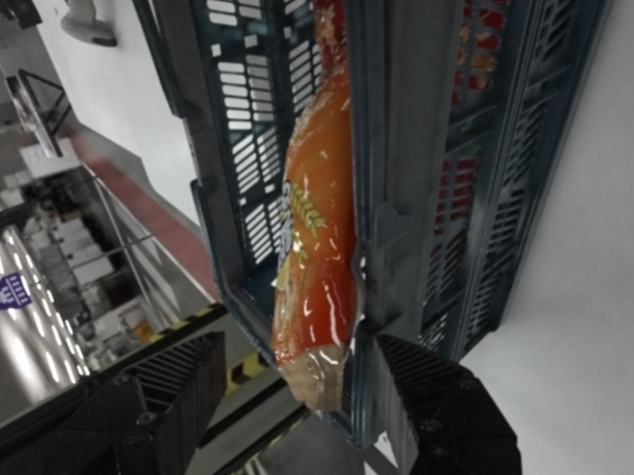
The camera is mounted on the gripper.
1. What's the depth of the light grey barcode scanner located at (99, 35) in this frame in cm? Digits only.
83.2
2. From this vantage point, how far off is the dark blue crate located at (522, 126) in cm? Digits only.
22.7
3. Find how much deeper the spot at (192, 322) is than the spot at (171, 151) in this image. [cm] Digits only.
97.5
